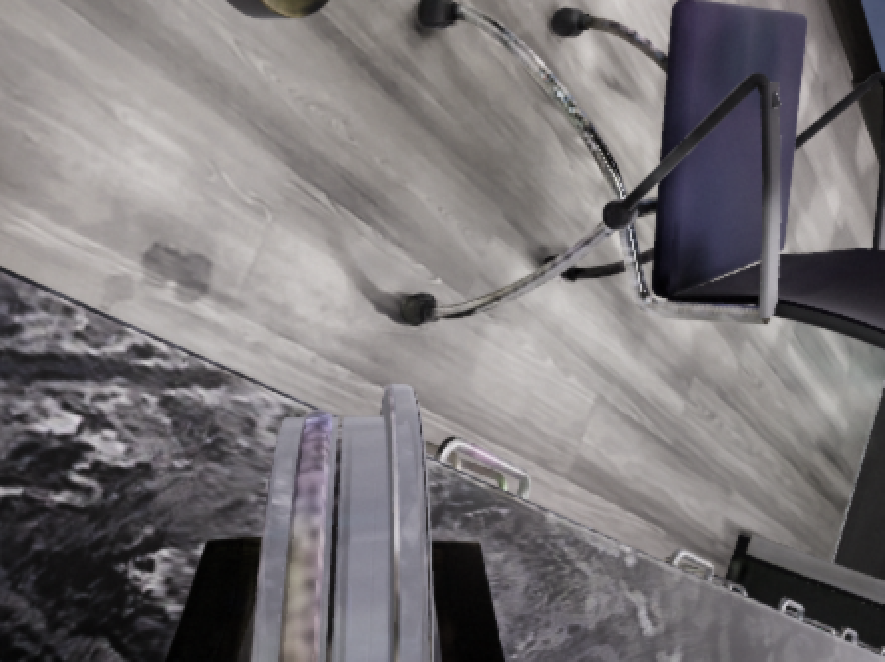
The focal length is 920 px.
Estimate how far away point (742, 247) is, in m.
1.498
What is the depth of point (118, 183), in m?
1.180
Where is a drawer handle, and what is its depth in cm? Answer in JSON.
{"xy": [496, 462], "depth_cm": 54.9}
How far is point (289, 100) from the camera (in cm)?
137.1
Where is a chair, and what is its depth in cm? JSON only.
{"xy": [714, 64], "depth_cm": 130.7}
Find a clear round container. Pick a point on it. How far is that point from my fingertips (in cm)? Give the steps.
Where the fingertips would meet: at (341, 610), depth: about 11.9 cm
Clear round container: at (356, 561), depth: about 9.8 cm
Forward = object depth - fingertip depth = 9.8 - 11.9 = -2.1 cm
Right of the fingertips: about 0.2 cm
Down from the fingertips: about -1.3 cm
Straight-line distance = sqrt(forward^2 + right^2 + down^2) = sqrt((-2.1)^2 + 0.2^2 + (-1.3)^2) = 2.5 cm
